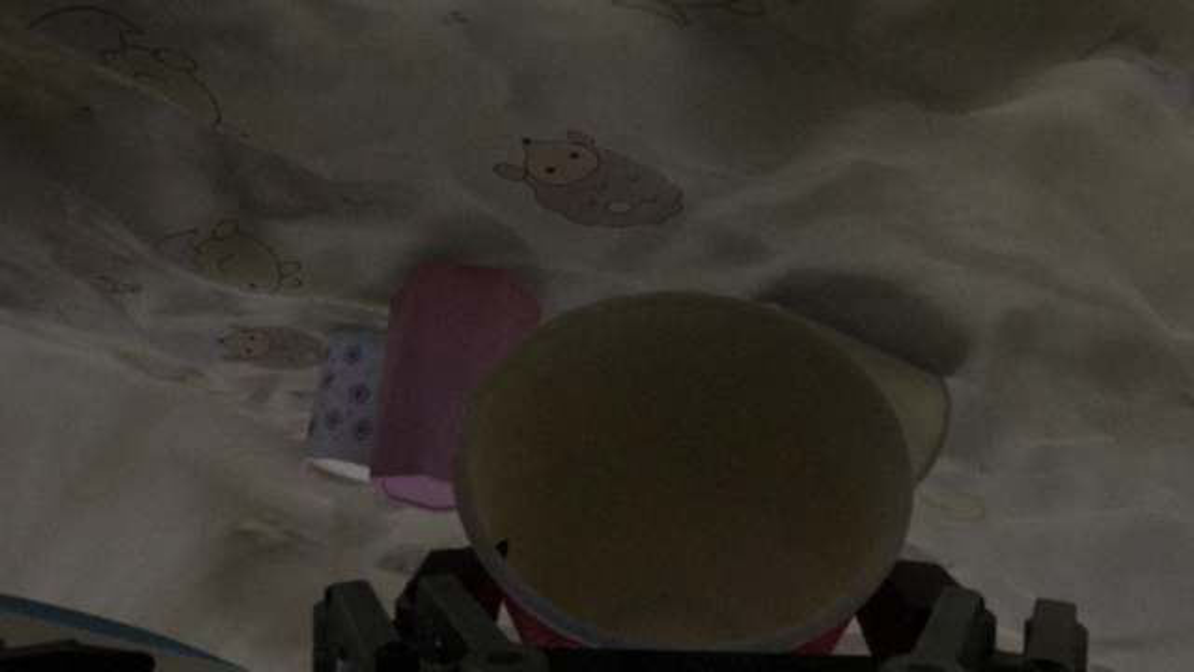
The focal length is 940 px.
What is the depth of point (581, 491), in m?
0.25
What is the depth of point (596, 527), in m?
0.26
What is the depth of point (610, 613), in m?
0.29
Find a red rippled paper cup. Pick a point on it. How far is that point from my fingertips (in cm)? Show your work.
Where the fingertips would meet: at (672, 545), depth ≈ 22.8 cm
Red rippled paper cup: at (657, 409), depth ≈ 23.8 cm
Ahead = object depth - fingertip depth = 23.8 - 22.8 = 1.0 cm
Right of the fingertips ≈ -0.3 cm
Down from the fingertips ≈ -3.2 cm
Total distance = √(ahead² + right² + down²) = √(1.0² + (-0.3)² + (-3.2)²) = 3.4 cm
